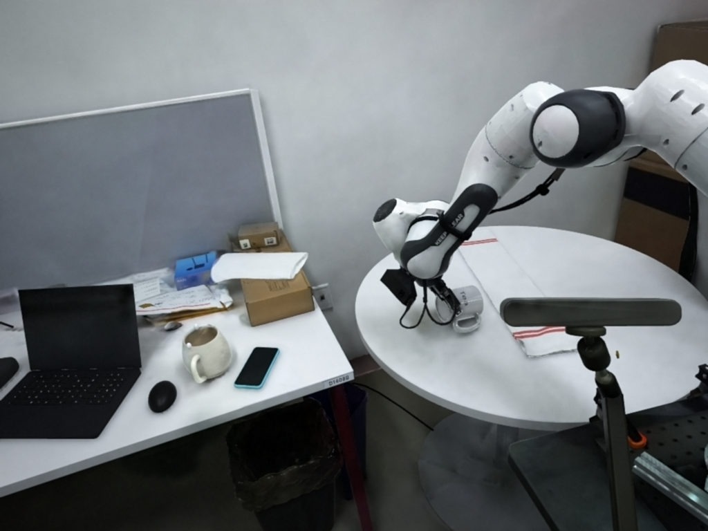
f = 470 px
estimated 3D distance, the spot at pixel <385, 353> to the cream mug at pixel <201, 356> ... 43.1 centimeters
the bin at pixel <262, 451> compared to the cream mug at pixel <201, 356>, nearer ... The cream mug
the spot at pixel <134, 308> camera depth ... 115.7 centimeters
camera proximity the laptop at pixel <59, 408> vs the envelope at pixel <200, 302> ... The laptop
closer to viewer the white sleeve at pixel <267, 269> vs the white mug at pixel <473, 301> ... The white mug
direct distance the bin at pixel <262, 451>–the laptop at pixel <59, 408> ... 65.5 centimeters
